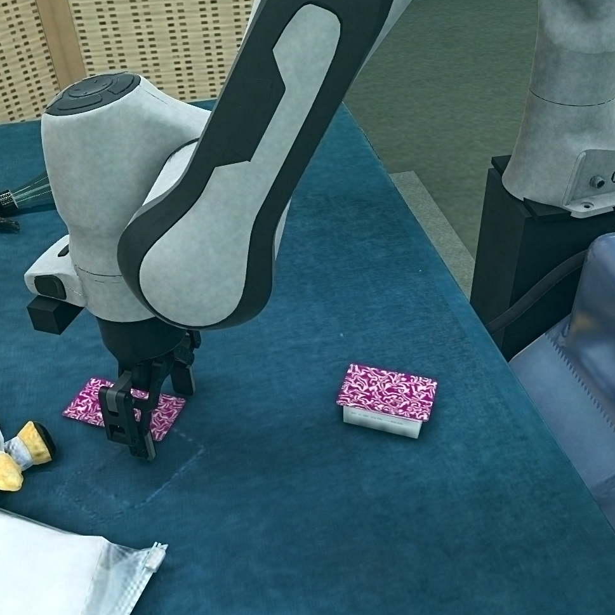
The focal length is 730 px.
### Compare the depth of the small white box near (x=350, y=416) and the green bottle near (x=35, y=192); which is closer to the camera?
the small white box

### Which one's further back, the surface at (x=358, y=27) or the surface at (x=324, y=292)?
the surface at (x=324, y=292)

### Tell me the distance from the viewpoint to the pink patterned rectangle near (x=79, y=412). Round it.
0.73 m

### the surface at (x=458, y=501) further than 0.3 m from cam
Return a boolean.
true

### Of the pink patterned box near (x=367, y=379) and the surface at (x=555, y=6), is the latter farther from the camera? Return a boolean.
true

### Compute the depth of the surface at (x=488, y=348) in camera coordinates. Round it.
0.79 m

